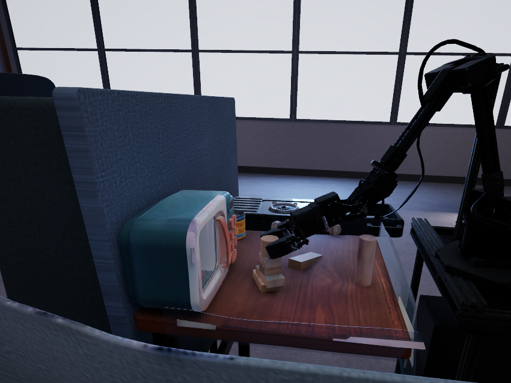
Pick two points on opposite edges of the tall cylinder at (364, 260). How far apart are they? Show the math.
True size ≈ 9.3 cm
Opposite edges: (361, 286), (368, 234)
Size in the image = √((368 - 361)² + (286 - 234)²) = 52 px
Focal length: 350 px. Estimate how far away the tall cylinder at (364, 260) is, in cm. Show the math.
Distance = focal length · true size / size in the image = 350 · 9.3 / 52 = 62.6 cm
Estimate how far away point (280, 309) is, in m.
0.54
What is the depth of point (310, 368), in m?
0.27
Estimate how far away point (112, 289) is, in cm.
48.5
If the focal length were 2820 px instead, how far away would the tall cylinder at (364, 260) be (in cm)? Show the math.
Distance = focal length · true size / size in the image = 2820 · 9.3 / 52 = 504.3 cm
